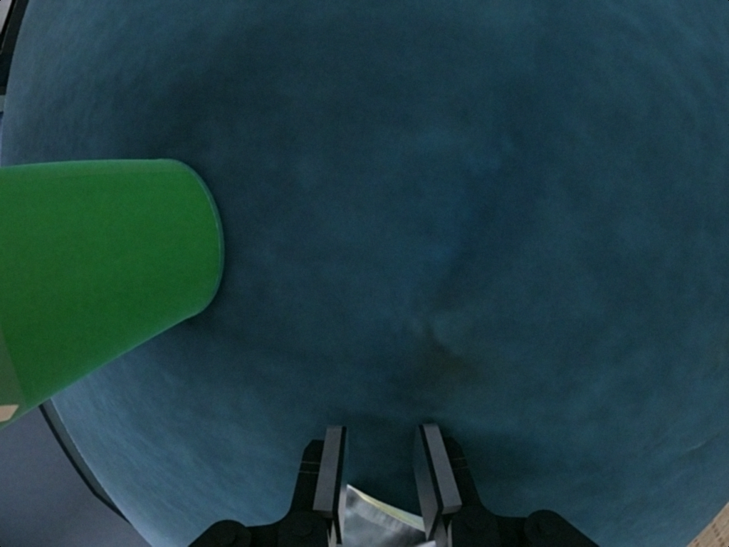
[request] what depth is point (x=379, y=533) at
[reply] 10.0 centimetres
[request] Give the 3D distance separating point (x=339, y=503) and point (x=428, y=454).
[reply] 3.1 centimetres
[request] is the camera less than 3 centimetres away from point (x=321, y=513)
True or false?
[reply] false
[request] What's the depth of point (x=473, y=539) in this frame?
[reply] 5.2 centimetres
[request] How far off is point (x=120, y=243) from whoever took this picture?
[reply] 6.1 centimetres
[request] Depth reading at point (x=106, y=267)?
[reply] 5.7 centimetres
[request] Please report the distance between the lens and point (x=428, y=454).
[reply] 8.3 centimetres
